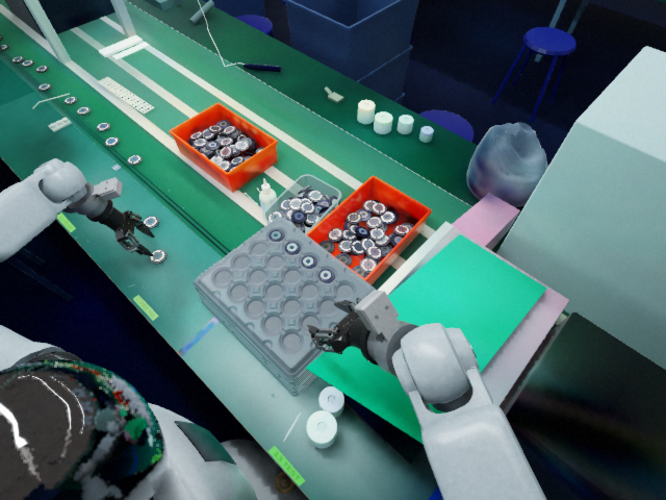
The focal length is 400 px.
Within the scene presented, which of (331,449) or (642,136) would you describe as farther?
(331,449)

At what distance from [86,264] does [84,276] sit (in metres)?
0.077

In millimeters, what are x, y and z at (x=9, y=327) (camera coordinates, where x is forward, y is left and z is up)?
(1863, 1515, -363)

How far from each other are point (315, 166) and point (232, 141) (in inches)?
11.96

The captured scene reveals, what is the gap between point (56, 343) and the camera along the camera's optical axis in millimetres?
1820

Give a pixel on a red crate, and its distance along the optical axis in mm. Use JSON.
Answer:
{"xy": [398, 198], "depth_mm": 1229}

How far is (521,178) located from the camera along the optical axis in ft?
3.862

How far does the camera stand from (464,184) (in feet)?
4.433

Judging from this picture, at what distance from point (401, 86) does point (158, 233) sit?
1741 millimetres

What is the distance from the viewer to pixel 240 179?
1.311m

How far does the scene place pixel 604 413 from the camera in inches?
27.81

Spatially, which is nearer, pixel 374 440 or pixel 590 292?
pixel 374 440

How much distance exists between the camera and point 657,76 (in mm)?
845

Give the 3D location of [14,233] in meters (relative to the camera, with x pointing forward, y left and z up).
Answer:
(0.781, 0.627, 0.032)

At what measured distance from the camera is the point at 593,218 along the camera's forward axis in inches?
33.68

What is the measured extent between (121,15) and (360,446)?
6.695 feet

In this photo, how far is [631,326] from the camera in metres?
0.958

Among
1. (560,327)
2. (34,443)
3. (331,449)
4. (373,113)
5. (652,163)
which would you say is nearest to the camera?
(34,443)
